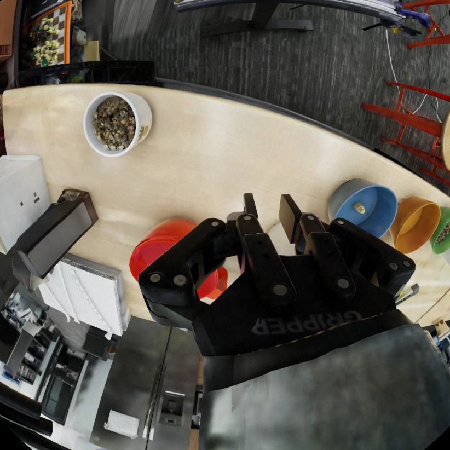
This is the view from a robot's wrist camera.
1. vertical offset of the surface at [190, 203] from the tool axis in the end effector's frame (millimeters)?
70mm down
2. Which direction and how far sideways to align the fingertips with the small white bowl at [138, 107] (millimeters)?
132mm to the left
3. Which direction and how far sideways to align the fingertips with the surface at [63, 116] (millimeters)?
295mm to the left
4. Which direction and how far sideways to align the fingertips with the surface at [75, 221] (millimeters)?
277mm to the left
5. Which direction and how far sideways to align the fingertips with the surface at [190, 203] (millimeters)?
88mm to the left
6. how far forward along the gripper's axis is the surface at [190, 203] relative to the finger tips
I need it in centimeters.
14.6cm
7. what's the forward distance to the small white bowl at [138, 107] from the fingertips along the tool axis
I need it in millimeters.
94mm
